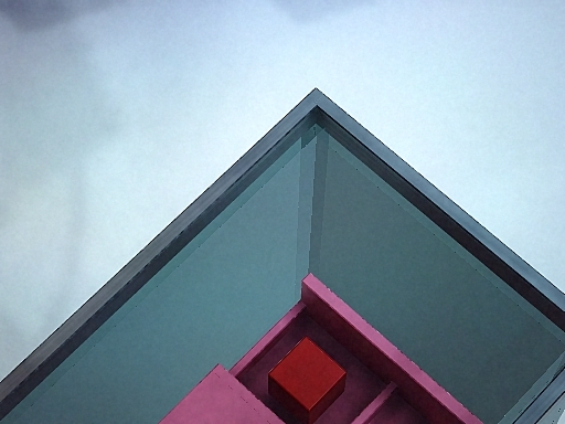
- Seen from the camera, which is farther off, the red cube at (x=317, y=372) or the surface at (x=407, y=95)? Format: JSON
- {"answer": "surface at (x=407, y=95)"}
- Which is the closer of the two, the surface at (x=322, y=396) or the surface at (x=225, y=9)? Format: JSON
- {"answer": "surface at (x=322, y=396)"}
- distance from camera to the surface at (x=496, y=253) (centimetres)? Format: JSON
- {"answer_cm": 34.2}
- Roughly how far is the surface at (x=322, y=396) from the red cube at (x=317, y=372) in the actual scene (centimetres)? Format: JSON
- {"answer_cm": 0.7}
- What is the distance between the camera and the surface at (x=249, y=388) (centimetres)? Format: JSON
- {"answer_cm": 43.3}
